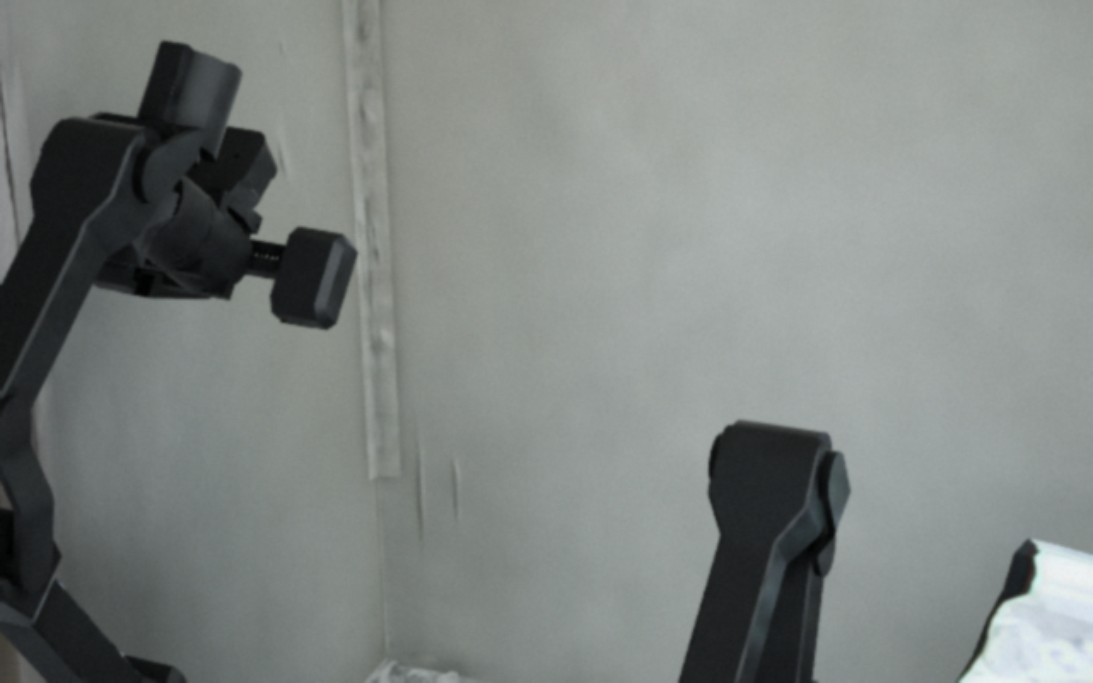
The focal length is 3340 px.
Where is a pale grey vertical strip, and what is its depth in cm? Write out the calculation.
Position in the image: (373, 238)
Endpoints: (369, 170), (373, 249)
Size in the image = sqrt((373 - 369)^2 + (249 - 170)^2) = 79 px
True size: about 6.8 cm
Depth = focal length * true size / size in the image = 3340 * 6.8 / 79 = 287.5 cm
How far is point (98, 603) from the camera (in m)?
2.424
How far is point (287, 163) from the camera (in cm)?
259.8
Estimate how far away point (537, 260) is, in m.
2.688
